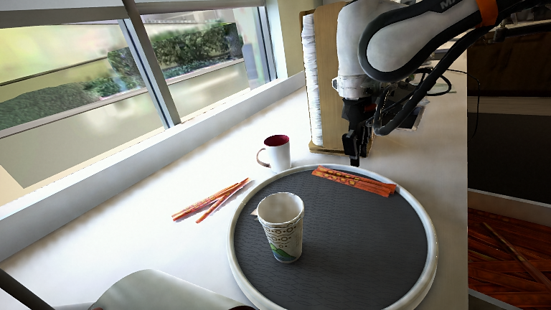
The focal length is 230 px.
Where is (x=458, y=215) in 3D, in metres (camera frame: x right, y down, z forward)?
(0.413, 0.137, 0.509)

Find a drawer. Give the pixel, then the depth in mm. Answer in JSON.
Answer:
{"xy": [524, 211], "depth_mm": 599}

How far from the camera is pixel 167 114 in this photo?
1.073 meters

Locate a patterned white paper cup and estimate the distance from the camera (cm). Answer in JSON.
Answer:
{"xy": [291, 240], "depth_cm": 41.1}

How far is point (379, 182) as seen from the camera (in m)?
0.599

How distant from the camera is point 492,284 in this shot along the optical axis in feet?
1.578

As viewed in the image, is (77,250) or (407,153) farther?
(407,153)

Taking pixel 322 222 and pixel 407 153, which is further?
pixel 407 153

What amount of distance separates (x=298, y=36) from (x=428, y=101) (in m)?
1.022

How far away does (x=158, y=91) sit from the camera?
101.9 centimetres

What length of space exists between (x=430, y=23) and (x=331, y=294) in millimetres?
432

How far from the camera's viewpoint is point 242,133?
114.2 centimetres

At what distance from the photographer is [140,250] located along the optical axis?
578 mm

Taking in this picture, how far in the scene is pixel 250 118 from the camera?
133.4 centimetres

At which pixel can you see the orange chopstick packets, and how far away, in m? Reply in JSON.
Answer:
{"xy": [341, 179], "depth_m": 0.643}

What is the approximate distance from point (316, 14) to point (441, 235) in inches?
24.24

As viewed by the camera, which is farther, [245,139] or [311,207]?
[245,139]

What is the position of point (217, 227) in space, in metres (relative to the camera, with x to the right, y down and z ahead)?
(-0.154, 0.194, 0.601)

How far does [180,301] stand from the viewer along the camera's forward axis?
14.4 centimetres

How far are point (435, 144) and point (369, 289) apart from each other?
1.992 feet
